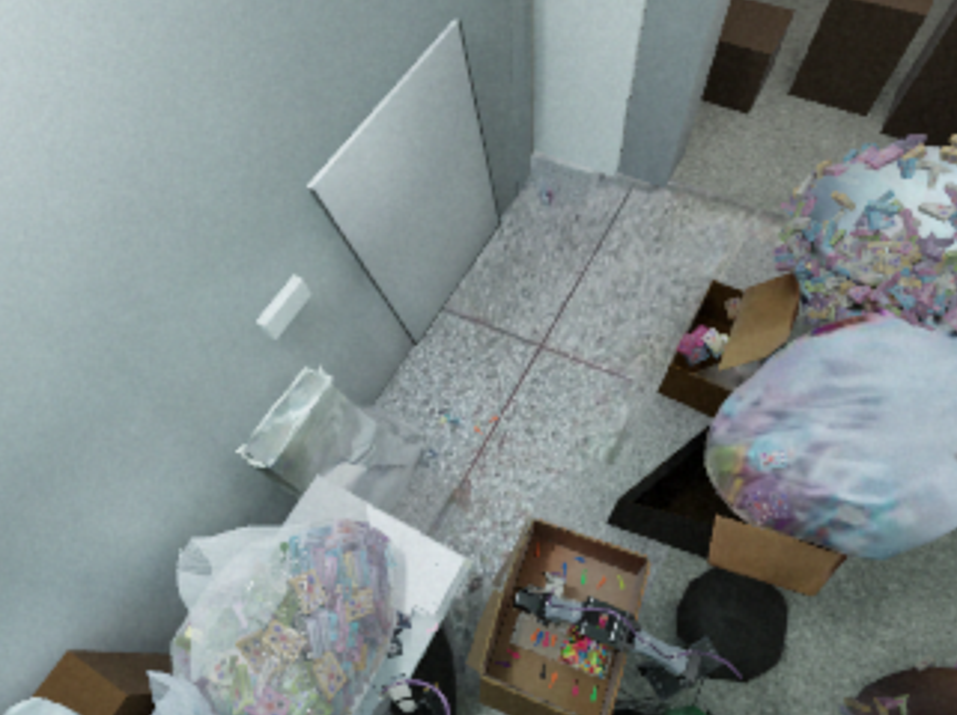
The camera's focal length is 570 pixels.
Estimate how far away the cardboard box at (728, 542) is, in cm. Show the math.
Physical span ≈ 64.2 cm
Edges: (652, 471), (776, 586)
Span in pixels = √((776 − 652)² + (586 − 471)²) = 169 px
Distance from the camera = focal length × physical span ÷ span in pixels = 570 × 64.2 ÷ 169 = 216.5 cm
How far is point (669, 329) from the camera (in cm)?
281.1
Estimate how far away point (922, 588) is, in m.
2.262
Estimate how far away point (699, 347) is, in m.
2.466
